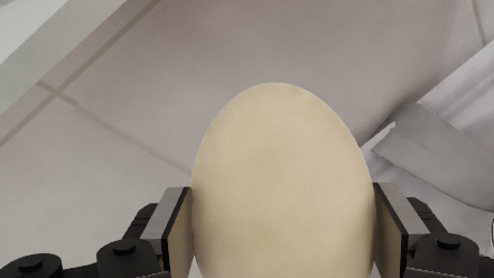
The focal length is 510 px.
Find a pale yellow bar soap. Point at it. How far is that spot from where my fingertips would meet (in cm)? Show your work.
Where the fingertips would meet: at (281, 218), depth: about 15.1 cm
Pale yellow bar soap: at (288, 275), depth: about 13.4 cm
Forward = object depth - fingertip depth = 13.4 - 15.1 = -1.7 cm
Right of the fingertips: about 0.1 cm
Down from the fingertips: about 1.2 cm
Total distance = sqrt(forward^2 + right^2 + down^2) = sqrt((-1.7)^2 + 0.1^2 + 1.2^2) = 2.1 cm
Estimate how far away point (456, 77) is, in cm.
48.8
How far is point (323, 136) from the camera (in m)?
0.143
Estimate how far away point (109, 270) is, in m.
0.102
